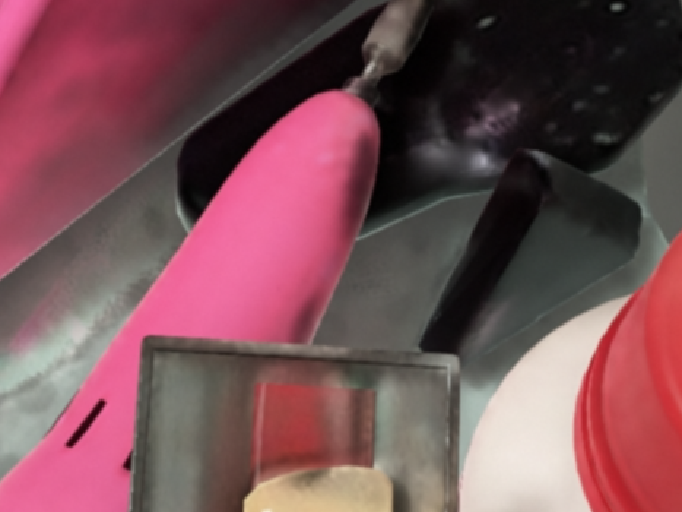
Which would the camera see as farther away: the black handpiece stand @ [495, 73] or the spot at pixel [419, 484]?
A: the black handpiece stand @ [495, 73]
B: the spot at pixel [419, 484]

A

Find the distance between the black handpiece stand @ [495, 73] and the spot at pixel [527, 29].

9 millimeters

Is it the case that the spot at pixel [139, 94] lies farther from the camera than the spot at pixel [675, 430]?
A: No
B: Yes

B

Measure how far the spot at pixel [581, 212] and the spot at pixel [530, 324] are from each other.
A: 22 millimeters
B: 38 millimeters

A

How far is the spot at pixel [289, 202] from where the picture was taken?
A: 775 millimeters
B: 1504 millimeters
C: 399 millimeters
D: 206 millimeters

D

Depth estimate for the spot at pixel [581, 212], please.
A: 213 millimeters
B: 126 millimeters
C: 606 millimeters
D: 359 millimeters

A

